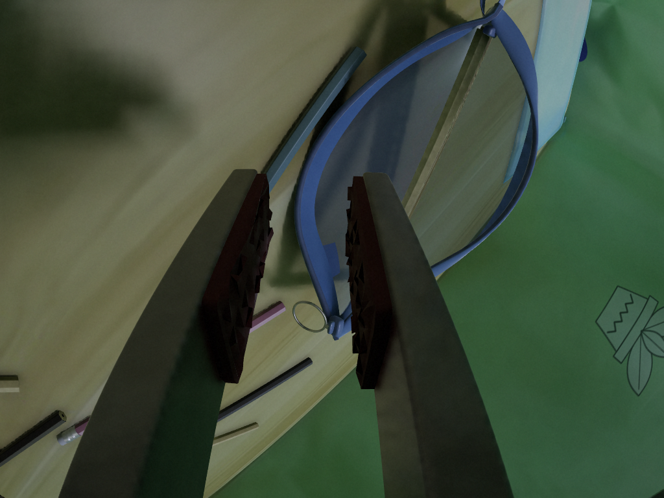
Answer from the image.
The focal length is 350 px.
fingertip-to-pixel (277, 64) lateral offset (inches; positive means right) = -0.7
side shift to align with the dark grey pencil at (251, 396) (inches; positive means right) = -2.6
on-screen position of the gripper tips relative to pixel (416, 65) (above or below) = below
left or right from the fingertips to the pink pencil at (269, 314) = left
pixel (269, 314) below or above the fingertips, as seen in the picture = below
